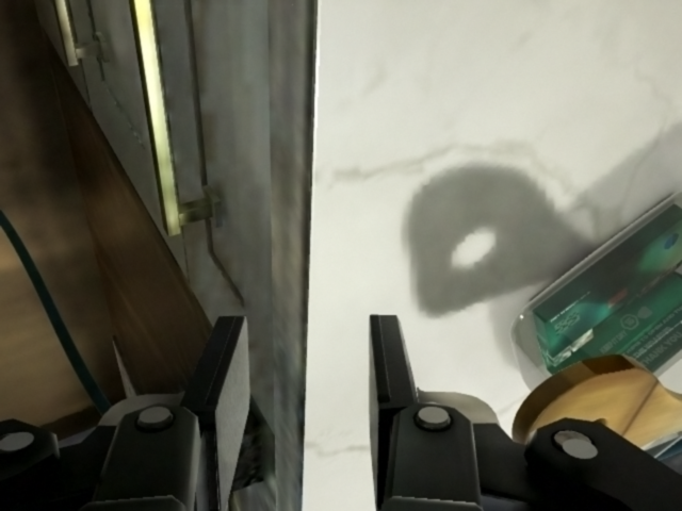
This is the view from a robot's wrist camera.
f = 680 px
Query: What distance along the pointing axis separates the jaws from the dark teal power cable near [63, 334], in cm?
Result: The dark teal power cable near [63, 334]: 34.5 centimetres.
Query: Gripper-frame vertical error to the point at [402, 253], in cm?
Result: The up/down move of the end effector in its own frame that lines it up with the point at [402, 253] is 1.6 centimetres down.
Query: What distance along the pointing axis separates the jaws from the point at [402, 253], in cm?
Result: The point at [402, 253]: 11.5 centimetres.
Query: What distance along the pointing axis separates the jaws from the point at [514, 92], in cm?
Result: The point at [514, 92]: 11.2 centimetres.
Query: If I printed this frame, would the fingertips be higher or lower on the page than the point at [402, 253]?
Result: The fingertips are lower in the frame.
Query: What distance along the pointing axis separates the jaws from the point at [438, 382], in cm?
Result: The point at [438, 382]: 16.7 centimetres.
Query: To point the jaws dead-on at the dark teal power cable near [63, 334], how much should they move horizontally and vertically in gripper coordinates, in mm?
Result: The gripper should go 206 millimetres left and 159 millimetres down.
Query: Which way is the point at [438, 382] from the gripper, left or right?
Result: Hmm, right.
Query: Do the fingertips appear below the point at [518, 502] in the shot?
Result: No.
